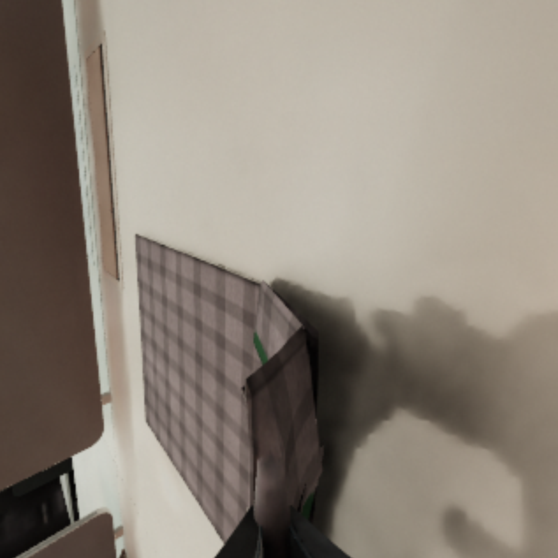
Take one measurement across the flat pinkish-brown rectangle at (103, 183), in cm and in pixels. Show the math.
Physical size ≈ 36.5 cm
Opposite edges: (93, 52), (110, 272)
Size in the image = √((110 − 93)² + (272 − 52)²) = 221 px
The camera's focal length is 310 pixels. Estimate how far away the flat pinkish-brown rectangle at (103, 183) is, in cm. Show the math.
Distance = focal length × physical size ÷ size in the image = 310 × 36.5 ÷ 221 = 51.2 cm
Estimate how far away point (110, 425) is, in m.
0.77
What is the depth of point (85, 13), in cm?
50.9
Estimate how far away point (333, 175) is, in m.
0.19
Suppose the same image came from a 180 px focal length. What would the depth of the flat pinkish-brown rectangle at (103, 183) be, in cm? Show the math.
Distance = focal length × physical size ÷ size in the image = 180 × 36.5 ÷ 221 = 29.7 cm
